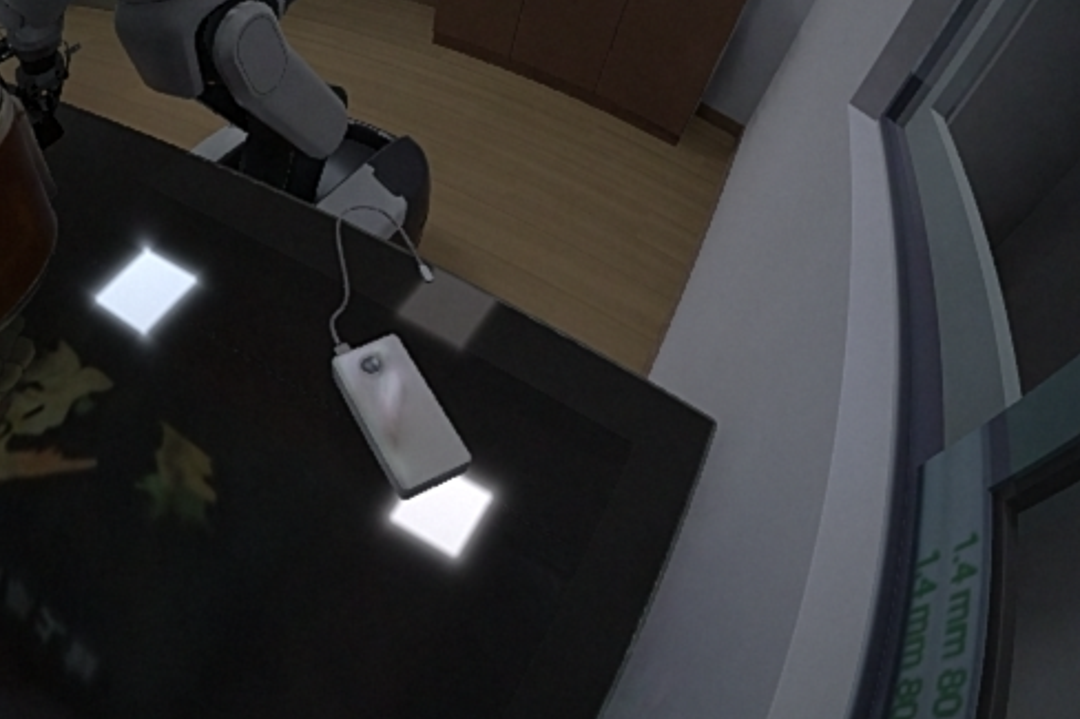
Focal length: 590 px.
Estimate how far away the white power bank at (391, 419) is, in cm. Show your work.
Actual size ≈ 7.1 cm
Edges: (365, 434), (433, 396)
Apparent size = sqrt((433 - 365)^2 + (434 - 396)^2) = 78 px
Distance = focal length * actual size / apparent size = 590 * 7.1 / 78 = 53.7 cm
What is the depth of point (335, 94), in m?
1.080
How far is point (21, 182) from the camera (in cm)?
44.3
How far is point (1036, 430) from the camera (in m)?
0.212
